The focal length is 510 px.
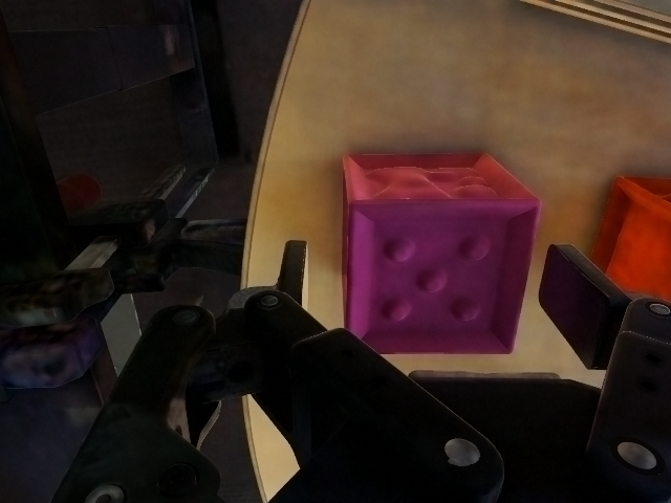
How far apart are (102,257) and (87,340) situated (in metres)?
0.048

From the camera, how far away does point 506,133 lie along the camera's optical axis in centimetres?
19.2

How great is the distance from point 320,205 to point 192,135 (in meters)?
1.019

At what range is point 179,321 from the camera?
0.361ft

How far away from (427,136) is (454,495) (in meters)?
0.145

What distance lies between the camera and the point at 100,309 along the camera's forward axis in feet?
0.855

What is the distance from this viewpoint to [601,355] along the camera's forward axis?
134 millimetres

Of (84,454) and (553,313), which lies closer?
(84,454)

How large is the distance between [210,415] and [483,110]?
14.2 centimetres

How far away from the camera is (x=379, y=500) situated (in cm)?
7.3

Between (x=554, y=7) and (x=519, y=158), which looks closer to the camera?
(x=554, y=7)

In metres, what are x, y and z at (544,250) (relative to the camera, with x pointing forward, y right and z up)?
(0.213, 0.086, 0.000)

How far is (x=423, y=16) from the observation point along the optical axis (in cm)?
17.5

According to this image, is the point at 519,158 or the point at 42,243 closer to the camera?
the point at 519,158

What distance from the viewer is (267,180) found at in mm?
198

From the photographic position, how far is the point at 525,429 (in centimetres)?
8.7

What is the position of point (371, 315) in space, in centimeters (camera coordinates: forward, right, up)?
(16.5, 1.2, -2.1)
